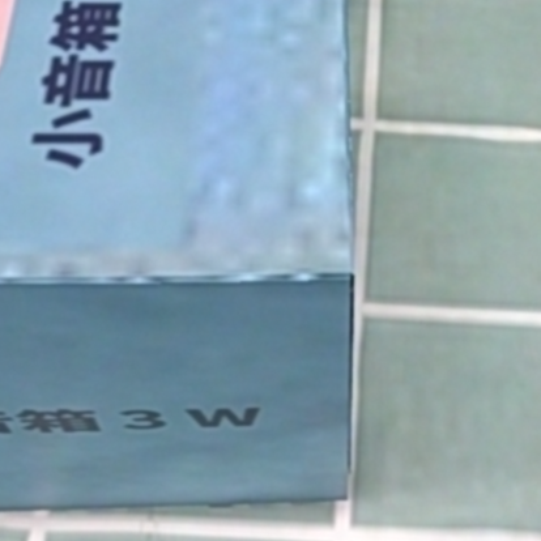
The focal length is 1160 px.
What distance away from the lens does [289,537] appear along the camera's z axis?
190 mm

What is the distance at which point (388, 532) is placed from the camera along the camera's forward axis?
190mm

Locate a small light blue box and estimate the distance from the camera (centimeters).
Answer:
(144,152), 12.4 centimeters

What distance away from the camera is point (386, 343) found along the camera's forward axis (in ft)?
0.67

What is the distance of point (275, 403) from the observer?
5.90 inches

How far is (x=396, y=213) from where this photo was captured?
0.705 feet

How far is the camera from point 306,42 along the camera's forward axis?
130 millimetres

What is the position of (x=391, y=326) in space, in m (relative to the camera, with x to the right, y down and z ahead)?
(0.021, 0.010, 0.205)

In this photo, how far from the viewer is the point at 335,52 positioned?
0.13 metres

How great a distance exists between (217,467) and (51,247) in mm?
64

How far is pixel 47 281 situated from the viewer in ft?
0.39

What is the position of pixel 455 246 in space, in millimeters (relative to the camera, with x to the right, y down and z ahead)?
(34, -4, 211)
